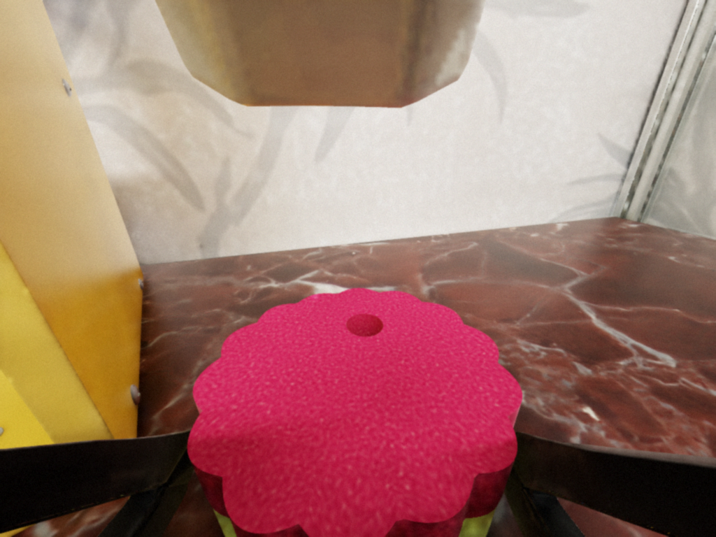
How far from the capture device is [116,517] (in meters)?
0.068

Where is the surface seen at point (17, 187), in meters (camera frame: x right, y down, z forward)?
(-0.094, -0.022, 0.079)

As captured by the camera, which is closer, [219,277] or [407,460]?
[407,460]

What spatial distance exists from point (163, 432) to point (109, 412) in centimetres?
2.9

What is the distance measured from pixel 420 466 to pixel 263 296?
17.4cm

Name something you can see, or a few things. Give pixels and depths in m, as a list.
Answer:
- pink round cleaning sponge (359,371): 0.095 m

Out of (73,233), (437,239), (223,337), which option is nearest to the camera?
(73,233)

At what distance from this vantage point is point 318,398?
86mm

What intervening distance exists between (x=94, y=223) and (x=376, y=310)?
150 millimetres

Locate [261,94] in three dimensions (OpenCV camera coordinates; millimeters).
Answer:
(-10, -18, 29)

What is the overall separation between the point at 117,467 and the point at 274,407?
35 millimetres

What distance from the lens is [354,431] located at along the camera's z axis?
0.076 m

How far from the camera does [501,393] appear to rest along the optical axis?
3.39 inches

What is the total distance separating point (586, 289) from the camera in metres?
0.218

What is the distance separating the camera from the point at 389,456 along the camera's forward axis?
0.229 feet

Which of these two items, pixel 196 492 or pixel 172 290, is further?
pixel 172 290

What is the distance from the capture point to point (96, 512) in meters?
0.092

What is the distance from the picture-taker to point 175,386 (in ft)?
0.457
